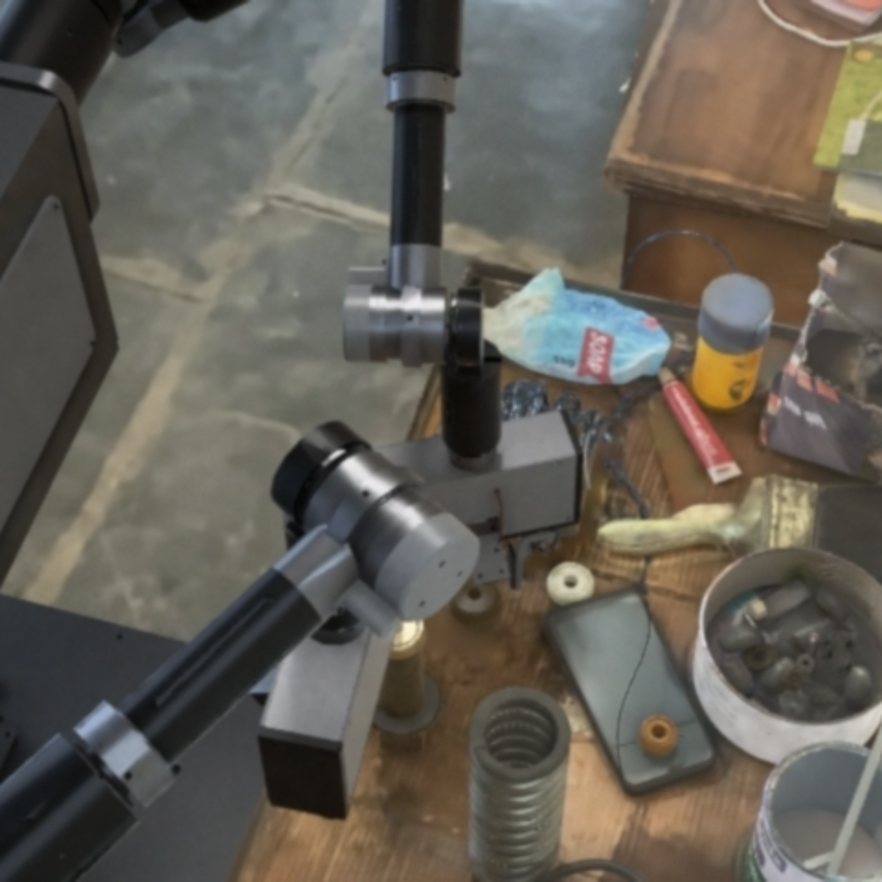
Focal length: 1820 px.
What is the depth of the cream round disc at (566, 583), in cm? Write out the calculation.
True size ≈ 3.5 cm
Edges: (548, 583), (593, 583)
Size in the image = 593 − 548 = 45 px
Depth = focal length × true size ÷ size in the image = 1820 × 3.5 ÷ 45 = 141.6 cm
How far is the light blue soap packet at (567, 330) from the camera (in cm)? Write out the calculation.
True size ≈ 14.0 cm
Edges: (508, 299), (651, 374)
Size in the image = √((651 − 508)² + (374 − 299)²) = 161 px
Depth = focal length × true size ÷ size in the image = 1820 × 14.0 ÷ 161 = 158.3 cm
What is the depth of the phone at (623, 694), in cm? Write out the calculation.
True size ≈ 8.0 cm
Edges: (584, 712), (678, 669)
Size in the image = √((678 − 584)² + (712 − 669)²) = 103 px
Depth = focal length × true size ÷ size in the image = 1820 × 8.0 ÷ 103 = 141.4 cm
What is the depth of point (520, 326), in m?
1.561
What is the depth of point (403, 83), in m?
1.189
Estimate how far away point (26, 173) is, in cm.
125.5
